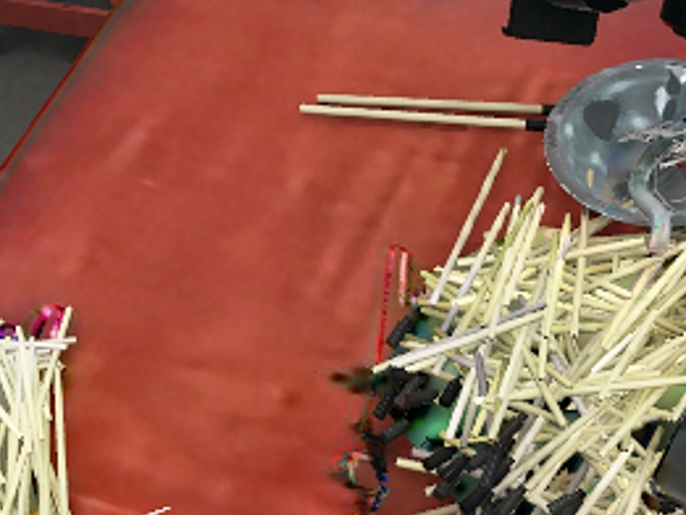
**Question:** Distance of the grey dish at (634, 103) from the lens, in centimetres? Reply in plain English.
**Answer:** Approximately 100.3 centimetres.

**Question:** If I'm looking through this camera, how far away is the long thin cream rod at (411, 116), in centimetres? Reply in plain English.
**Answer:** It's about 104.4 centimetres away.

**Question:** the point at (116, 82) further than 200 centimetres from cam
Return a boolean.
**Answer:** false

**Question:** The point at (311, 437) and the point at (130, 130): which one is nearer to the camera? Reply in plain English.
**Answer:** the point at (311, 437)

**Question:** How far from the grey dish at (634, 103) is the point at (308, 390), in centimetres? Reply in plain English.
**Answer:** roughly 34.0 centimetres

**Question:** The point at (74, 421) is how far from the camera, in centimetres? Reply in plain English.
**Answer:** The camera is 89.9 centimetres from the point at (74, 421).

